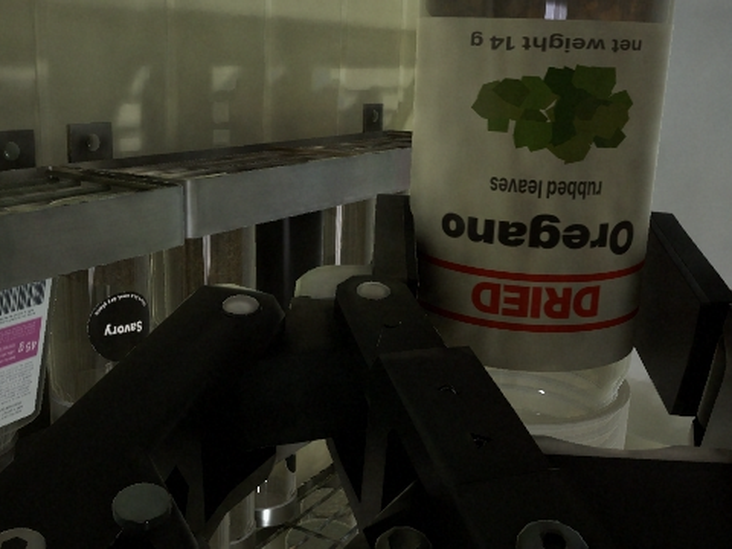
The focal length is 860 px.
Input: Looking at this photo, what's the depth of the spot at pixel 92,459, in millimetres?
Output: Depth: 87mm.
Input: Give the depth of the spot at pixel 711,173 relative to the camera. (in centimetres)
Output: It's 67cm away.
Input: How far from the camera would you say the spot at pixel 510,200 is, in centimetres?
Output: I'd estimate 14cm.
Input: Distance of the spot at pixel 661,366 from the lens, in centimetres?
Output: The depth is 15cm.
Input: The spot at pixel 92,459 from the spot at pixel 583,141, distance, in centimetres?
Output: approx 9cm
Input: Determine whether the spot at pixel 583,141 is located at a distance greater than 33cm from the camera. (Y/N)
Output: N
